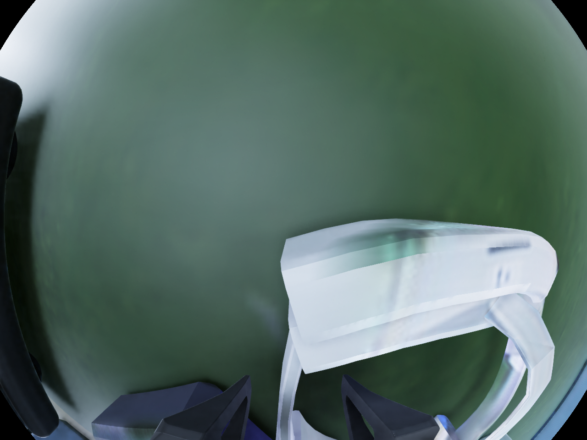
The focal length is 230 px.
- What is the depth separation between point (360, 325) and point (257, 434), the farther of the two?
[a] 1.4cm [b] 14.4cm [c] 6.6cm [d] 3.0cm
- c
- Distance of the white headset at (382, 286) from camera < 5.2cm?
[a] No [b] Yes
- a
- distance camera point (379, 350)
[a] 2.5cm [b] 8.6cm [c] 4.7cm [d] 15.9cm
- b
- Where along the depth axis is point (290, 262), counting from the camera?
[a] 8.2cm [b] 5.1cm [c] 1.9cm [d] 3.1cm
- a
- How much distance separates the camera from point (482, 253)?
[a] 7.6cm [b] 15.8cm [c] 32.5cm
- a
